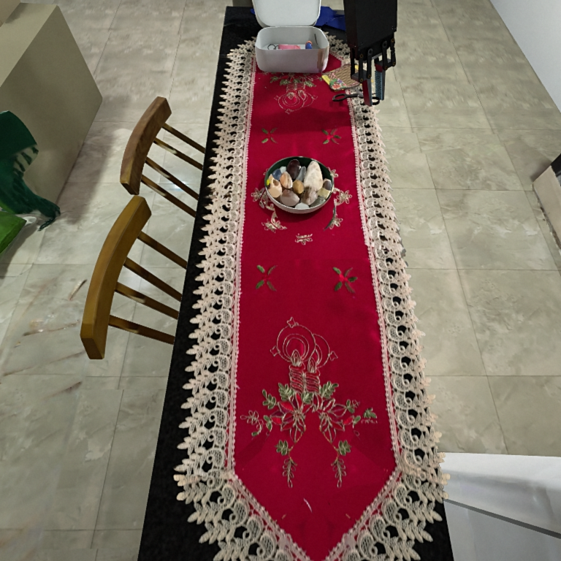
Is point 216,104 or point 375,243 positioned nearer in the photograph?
point 375,243

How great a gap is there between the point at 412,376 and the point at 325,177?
43.0 centimetres

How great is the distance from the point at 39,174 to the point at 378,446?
219.0 cm

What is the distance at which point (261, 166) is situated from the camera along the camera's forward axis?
2.373 feet

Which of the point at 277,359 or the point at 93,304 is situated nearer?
the point at 277,359

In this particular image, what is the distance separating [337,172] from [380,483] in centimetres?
58.6

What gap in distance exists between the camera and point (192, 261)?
2.015 ft

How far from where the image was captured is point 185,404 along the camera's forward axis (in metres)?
0.50

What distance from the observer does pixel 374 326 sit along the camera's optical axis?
56.6 cm

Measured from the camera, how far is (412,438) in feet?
1.60

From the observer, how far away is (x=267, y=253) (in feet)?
2.05

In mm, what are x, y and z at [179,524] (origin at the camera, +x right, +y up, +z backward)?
(-134, -323, -436)

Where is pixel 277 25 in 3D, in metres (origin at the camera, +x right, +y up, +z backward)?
(-0.009, 0.700, -0.902)

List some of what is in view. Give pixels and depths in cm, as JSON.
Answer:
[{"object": "wooden chair", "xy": [115, 245], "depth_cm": 79.0}, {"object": "red lace table runner", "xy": [318, 401], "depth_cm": 50.8}, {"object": "white bowl", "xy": [277, 164], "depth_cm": 70.1}]

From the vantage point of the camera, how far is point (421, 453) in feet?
1.58

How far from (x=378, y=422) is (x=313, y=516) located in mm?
156

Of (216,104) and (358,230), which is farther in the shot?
(216,104)

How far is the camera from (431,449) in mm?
483
